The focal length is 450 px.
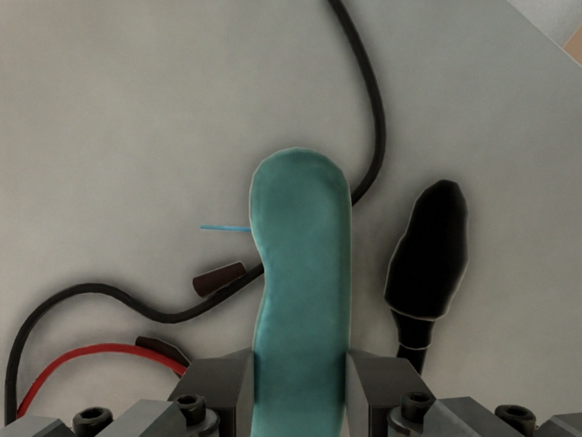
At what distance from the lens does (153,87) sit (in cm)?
13.7

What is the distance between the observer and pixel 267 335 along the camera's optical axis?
0.113 meters

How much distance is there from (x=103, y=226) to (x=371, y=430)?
4.15 inches

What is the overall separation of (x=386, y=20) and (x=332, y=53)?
0.061 feet

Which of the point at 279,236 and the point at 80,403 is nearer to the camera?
the point at 279,236

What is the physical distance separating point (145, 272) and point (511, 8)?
0.454ft

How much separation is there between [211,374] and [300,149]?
0.055 m

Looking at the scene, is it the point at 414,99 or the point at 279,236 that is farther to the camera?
the point at 414,99

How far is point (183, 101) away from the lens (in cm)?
13.8

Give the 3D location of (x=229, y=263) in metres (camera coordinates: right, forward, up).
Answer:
(-0.020, 0.146, -0.015)

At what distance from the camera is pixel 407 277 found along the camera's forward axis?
12.4 centimetres

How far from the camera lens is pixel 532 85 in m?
0.138

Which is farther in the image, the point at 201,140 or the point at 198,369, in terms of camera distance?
the point at 201,140

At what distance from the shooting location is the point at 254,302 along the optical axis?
148 mm

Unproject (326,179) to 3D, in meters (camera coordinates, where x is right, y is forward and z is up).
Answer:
(0.008, 0.106, 0.009)

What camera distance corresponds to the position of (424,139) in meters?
0.140

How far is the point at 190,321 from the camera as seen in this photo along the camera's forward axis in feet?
0.489

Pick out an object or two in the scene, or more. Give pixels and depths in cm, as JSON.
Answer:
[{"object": "teal handle", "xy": [298, 196], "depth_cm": 10.7}, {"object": "dark brown cylinder", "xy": [227, 273], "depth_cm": 14.1}]
